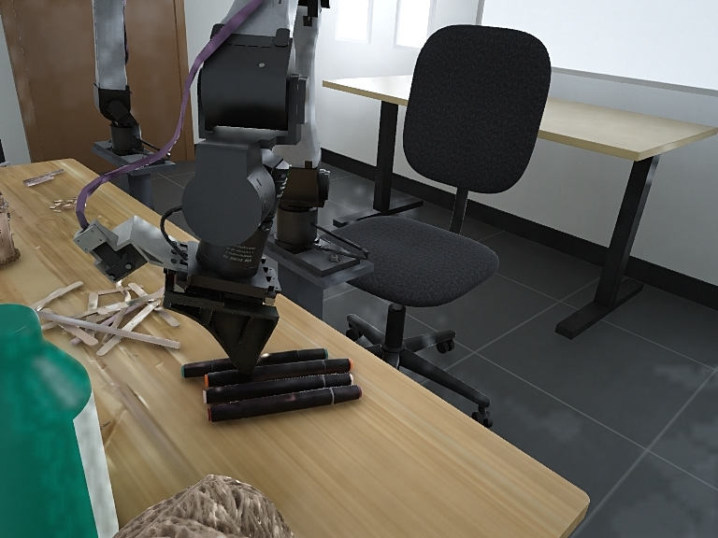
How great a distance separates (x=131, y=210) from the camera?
0.955 m

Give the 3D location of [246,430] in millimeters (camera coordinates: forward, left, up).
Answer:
(498, 102, -146)

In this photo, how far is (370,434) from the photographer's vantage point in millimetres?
502

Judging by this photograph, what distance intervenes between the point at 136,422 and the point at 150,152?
34.71 inches

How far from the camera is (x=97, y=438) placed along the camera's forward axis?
13.76 inches

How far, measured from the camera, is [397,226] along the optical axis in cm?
164.9

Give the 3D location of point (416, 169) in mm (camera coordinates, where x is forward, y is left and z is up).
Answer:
(1676, -175, 303)

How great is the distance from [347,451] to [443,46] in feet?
4.420

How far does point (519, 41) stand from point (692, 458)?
1.236 metres

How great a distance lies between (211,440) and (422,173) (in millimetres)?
1302

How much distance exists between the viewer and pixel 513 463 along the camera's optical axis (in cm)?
48.2

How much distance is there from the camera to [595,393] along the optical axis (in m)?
1.771

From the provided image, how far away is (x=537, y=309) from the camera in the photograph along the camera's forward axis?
2242 mm

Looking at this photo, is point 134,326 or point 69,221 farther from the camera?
point 69,221

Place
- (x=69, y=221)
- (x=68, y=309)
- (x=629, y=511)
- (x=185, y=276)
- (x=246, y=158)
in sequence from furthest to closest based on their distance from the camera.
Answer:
(x=629, y=511), (x=69, y=221), (x=68, y=309), (x=185, y=276), (x=246, y=158)

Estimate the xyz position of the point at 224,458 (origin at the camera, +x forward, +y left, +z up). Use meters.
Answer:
(0.467, 0.114, -0.161)

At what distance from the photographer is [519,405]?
5.557ft

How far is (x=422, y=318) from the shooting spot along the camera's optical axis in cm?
212.6

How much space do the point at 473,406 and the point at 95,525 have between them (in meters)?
1.440

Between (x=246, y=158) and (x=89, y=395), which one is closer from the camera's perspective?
(x=89, y=395)

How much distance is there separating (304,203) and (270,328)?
0.337m

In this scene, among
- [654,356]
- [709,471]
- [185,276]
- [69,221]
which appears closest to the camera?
[185,276]

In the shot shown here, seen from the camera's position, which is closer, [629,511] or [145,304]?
[145,304]
